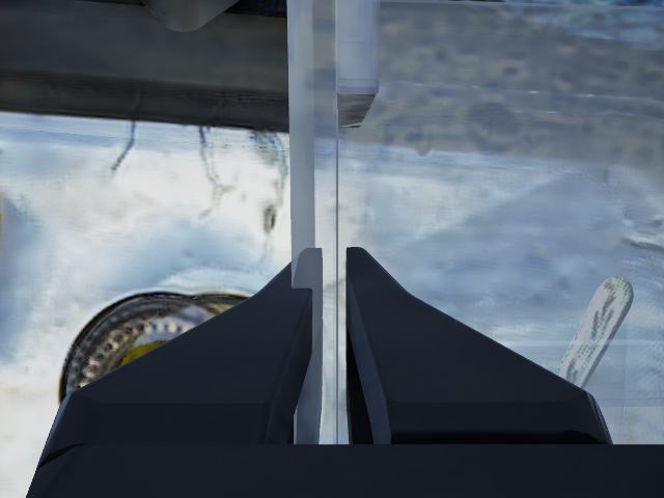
Distance of pixel (9, 340) from camera < 20 cm? Return a boolean.
false
For this image, determine the depth of pixel (635, 466). Report lengths in centimeters. Round it.
about 8 cm
From the camera, how far is pixel (278, 198) in centimeters? Round it.
about 43 cm
i need the depth for pixel (210, 238)
Report lengths in centimeters. Round it.
about 43 cm
Estimate the real-world distance between pixel (0, 473) and pixel (206, 220). Report lengths in centimeters. Round it.
about 15 cm
i need the depth for pixel (0, 473)
Report lengths in centimeters. Round it.
about 42 cm
camera to pixel (206, 220) distance pls
Report lengths in centimeters. Round it.
about 43 cm
